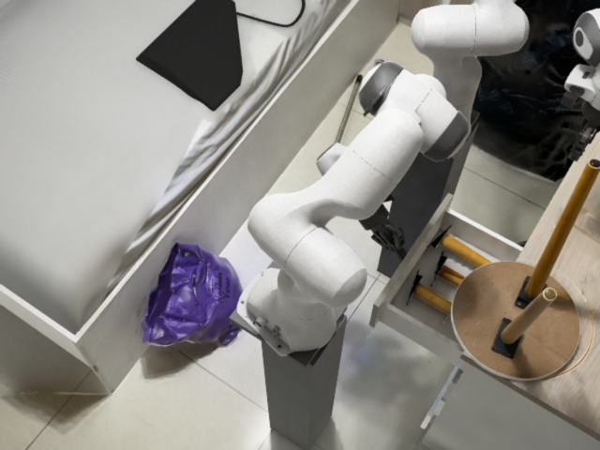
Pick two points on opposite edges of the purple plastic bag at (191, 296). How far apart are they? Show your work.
Actual size: about 30.2 cm
Edges: (189, 342), (194, 244)
Size in pixels = sqrt((194 - 189)^2 + (342 - 244)^2) = 98 px
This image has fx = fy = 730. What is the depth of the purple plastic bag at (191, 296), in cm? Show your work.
Distance from the camera = focal length * actual size / size in pixels = 730 * 30.2 / 98 = 225.0 cm
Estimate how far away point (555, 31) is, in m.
2.302
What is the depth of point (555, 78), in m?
2.336
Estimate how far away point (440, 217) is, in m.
1.849
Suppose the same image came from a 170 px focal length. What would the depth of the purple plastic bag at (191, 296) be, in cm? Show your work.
Distance from the camera = focal length * actual size / size in pixels = 170 * 30.2 / 98 = 52.4 cm
